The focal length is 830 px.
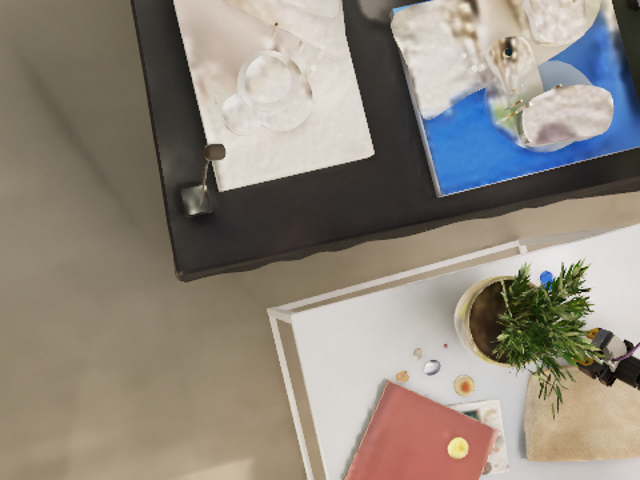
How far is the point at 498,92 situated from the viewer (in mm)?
1831

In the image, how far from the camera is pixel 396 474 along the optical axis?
1.748 metres

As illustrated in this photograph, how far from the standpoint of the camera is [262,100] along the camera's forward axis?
161.6 centimetres

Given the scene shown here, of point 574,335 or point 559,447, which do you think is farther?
point 559,447

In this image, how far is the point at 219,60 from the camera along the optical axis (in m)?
1.739

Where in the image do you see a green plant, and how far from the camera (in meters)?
(523, 318), 1.678 meters

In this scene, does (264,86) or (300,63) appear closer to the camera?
(264,86)

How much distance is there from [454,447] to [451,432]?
3.1 centimetres

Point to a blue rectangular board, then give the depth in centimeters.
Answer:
(471, 54), 182.8 centimeters

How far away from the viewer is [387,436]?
1.749m

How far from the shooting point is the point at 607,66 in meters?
1.871

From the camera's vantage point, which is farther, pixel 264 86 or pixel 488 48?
pixel 488 48

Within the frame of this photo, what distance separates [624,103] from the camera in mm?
1872

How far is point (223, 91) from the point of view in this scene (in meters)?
1.737

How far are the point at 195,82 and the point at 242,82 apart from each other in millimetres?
147

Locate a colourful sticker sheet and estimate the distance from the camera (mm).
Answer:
[474,408], 1791 mm

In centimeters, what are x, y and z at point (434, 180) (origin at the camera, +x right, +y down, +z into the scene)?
(24.8, -12.9, 183.0)

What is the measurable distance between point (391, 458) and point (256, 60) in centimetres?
85.8

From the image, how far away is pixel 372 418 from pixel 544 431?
0.369 meters

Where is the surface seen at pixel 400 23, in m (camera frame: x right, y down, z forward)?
(0.174, -0.468, 1.811)
